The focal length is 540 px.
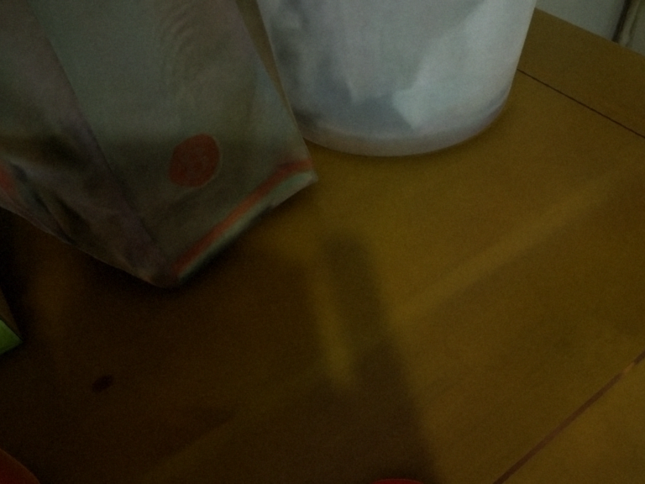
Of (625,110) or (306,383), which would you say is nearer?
(306,383)

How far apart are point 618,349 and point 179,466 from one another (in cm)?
18.1

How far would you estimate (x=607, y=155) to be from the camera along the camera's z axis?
0.30 m

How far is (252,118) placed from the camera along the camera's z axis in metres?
0.24

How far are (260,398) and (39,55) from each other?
0.15 m

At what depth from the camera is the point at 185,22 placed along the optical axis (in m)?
0.19

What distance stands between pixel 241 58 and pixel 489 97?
149mm

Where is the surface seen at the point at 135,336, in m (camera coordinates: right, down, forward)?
(-0.083, 0.042, 0.245)

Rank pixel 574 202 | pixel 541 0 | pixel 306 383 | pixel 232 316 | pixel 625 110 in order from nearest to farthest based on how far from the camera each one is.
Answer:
pixel 306 383 < pixel 232 316 < pixel 574 202 < pixel 625 110 < pixel 541 0

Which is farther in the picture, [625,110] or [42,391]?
[625,110]

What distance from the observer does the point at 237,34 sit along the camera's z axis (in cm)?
21.8

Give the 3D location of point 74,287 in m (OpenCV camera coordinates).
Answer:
(-0.119, 0.022, 0.268)

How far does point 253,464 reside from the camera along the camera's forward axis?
0.20 meters

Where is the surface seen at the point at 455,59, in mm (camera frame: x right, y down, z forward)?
(66, -91, 263)

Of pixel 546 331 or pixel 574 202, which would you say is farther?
pixel 574 202

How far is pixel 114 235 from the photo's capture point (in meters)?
0.23

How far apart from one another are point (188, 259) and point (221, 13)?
0.353ft

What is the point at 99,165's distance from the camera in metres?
0.21

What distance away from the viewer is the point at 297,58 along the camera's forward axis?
277 mm

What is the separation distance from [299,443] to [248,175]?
0.12m

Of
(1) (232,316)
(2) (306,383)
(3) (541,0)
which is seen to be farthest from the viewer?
(3) (541,0)

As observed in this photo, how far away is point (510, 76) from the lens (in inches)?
12.09

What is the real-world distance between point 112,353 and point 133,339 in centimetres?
1.0
